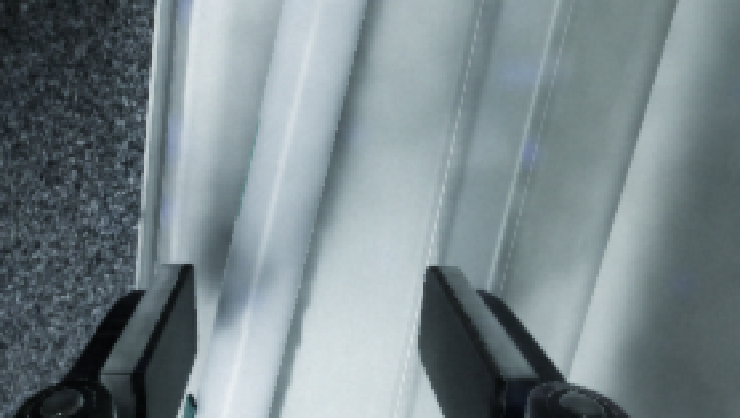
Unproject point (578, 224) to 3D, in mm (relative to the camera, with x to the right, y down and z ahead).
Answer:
(41, 2, 116)

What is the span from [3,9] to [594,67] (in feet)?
2.501

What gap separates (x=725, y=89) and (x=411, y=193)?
0.359 meters

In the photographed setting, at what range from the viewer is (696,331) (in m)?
0.416

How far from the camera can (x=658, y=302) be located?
0.442m

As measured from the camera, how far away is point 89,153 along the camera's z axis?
26.94 inches

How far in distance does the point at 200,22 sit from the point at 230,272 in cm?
5.4

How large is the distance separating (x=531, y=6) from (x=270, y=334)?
0.088m

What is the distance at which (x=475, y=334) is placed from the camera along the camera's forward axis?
8.7cm

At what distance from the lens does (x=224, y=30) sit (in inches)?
3.95

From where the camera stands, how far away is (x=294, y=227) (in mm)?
104

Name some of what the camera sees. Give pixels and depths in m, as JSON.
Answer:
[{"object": "green capped white marker", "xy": [283, 222], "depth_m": 0.103}]

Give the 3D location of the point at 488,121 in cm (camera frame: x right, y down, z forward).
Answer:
(2.4, -2.1, 12.0)

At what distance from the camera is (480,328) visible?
0.088 m

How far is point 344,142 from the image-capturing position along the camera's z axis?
120 millimetres
